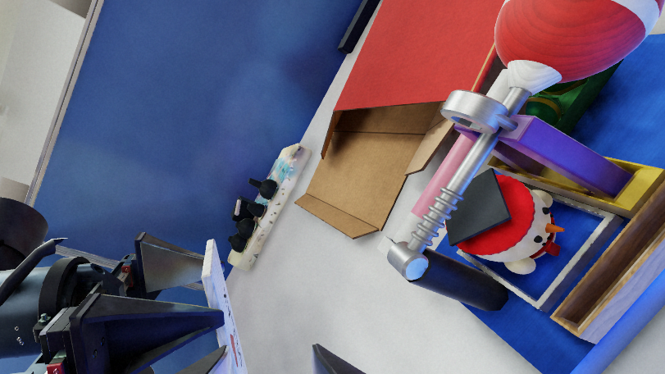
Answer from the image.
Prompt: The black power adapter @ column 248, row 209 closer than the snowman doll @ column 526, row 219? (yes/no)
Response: No.

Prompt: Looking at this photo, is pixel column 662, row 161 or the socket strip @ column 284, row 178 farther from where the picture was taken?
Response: The socket strip @ column 284, row 178, I'd say.

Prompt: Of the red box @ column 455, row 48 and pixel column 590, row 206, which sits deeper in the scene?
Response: That would be the red box @ column 455, row 48.

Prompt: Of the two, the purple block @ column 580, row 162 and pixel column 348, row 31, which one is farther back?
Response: It's pixel column 348, row 31.

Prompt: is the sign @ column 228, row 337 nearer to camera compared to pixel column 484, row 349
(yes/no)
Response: Yes.

